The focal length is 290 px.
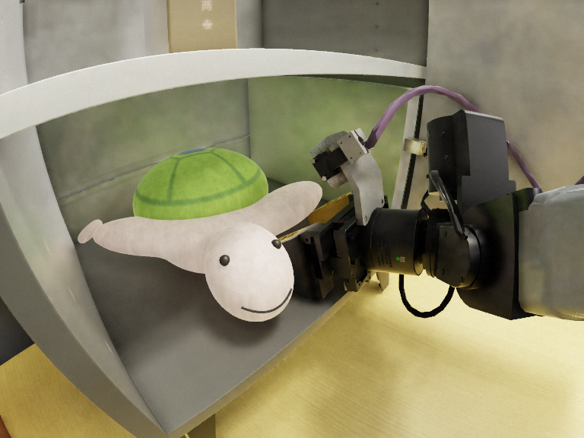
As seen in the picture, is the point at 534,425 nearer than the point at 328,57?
No

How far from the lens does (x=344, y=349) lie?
1.140ft

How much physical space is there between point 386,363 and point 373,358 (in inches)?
0.72

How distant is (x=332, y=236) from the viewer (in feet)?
0.760

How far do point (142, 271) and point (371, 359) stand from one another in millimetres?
296

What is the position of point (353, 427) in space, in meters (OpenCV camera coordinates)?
(0.067, 0.228, 0.252)

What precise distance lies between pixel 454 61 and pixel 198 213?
302 millimetres

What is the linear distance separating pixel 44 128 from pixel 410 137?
0.441m

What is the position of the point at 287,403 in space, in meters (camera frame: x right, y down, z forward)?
(-0.005, 0.210, 0.282)

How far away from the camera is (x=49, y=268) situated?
9.1 centimetres

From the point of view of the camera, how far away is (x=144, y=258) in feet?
0.977

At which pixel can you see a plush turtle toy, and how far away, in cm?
[240,253], 18.7 cm

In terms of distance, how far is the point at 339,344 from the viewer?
0.354 m

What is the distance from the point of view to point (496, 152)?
162 mm

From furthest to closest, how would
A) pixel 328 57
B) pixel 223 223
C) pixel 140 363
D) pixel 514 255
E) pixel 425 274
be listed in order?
pixel 425 274, pixel 223 223, pixel 140 363, pixel 328 57, pixel 514 255

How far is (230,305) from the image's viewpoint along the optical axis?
0.612ft

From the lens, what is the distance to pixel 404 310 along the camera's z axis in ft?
1.312

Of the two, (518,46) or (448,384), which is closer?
(518,46)
